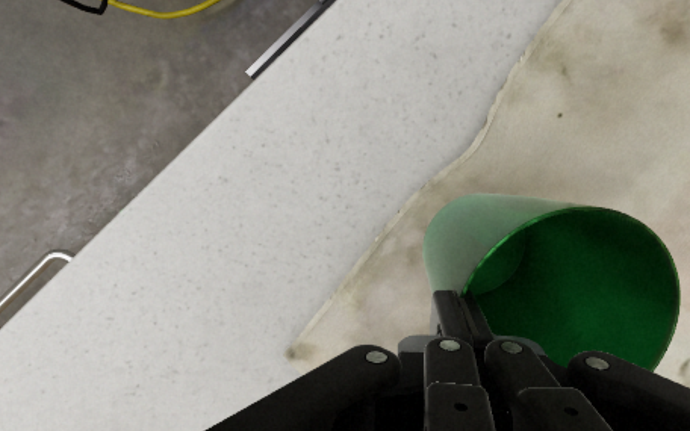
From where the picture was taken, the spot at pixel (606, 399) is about 11.2 cm away.
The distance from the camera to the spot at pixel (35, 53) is 101.8 cm.
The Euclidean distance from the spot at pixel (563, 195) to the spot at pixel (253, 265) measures 17.7 cm.
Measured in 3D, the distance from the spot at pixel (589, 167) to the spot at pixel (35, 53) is 108.2 cm.
